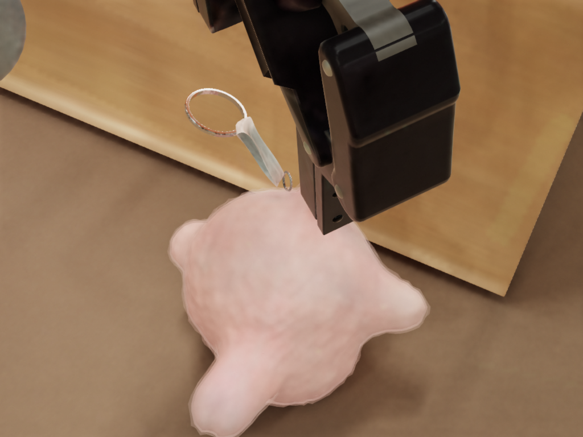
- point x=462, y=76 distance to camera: 430 millimetres
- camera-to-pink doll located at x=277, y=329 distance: 393 millimetres
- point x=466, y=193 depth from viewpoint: 465 millimetres
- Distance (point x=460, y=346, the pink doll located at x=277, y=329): 115 millimetres
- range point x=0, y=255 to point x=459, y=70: 218 millimetres
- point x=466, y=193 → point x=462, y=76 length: 59 millimetres
